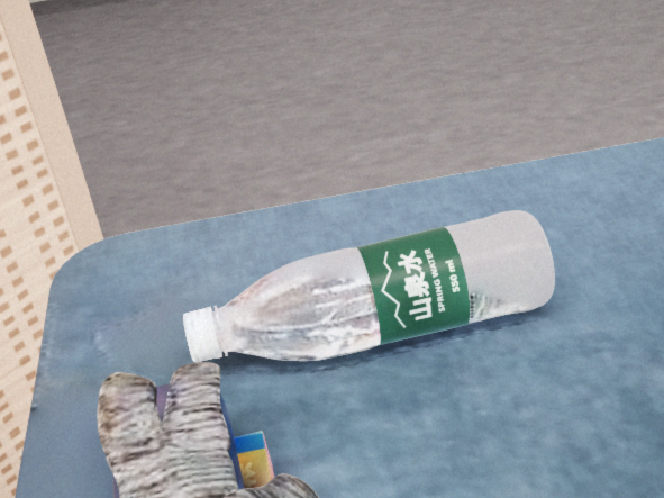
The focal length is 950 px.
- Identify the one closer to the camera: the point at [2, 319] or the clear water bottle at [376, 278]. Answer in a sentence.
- That's the clear water bottle at [376, 278].
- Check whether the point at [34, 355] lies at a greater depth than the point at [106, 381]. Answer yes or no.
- yes
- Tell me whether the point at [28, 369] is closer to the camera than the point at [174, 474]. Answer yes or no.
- no
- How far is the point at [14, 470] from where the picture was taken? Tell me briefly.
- Roughly 1.083 metres.
